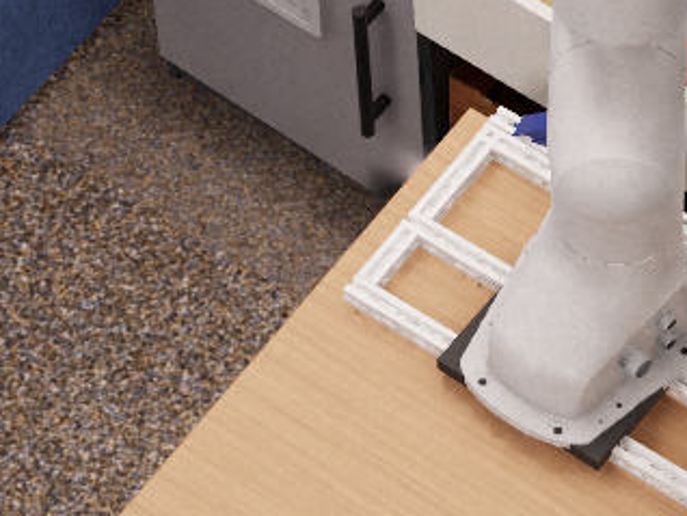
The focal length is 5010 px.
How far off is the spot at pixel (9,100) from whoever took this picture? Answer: 5.03 m
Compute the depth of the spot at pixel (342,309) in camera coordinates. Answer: 4.33 m
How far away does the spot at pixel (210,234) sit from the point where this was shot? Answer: 5.01 m
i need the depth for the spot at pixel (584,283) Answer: 4.17 m
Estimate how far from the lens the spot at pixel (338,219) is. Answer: 5.01 m
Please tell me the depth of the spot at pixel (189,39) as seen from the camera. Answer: 5.00 m
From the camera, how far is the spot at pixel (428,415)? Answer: 4.26 m
